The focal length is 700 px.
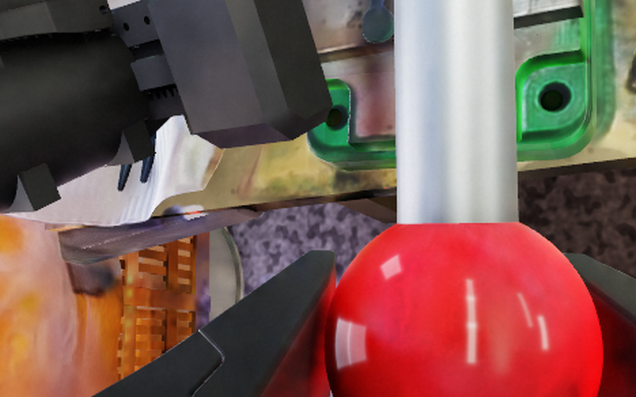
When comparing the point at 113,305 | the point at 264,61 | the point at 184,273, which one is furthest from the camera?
the point at 184,273

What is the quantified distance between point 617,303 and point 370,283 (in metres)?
0.030

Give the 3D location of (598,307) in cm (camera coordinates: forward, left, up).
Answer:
(8.7, -3.5, -1.4)

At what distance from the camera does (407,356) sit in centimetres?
7.6

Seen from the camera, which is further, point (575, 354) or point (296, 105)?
point (296, 105)

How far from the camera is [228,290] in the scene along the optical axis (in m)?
1.044

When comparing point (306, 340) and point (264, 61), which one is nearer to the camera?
point (306, 340)

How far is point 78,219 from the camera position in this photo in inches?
19.14

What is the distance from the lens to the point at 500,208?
0.085 m

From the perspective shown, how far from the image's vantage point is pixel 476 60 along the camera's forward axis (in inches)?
3.33

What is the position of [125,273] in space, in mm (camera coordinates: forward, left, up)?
(631, 168, -66)

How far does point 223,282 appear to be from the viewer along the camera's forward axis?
3.394 ft

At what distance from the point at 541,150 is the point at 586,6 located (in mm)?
75

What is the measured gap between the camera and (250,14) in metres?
0.207

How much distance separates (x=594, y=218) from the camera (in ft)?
2.789

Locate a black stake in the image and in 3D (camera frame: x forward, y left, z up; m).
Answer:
(377,21), at (0.356, -0.030, 0.090)

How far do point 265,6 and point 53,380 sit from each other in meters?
0.387
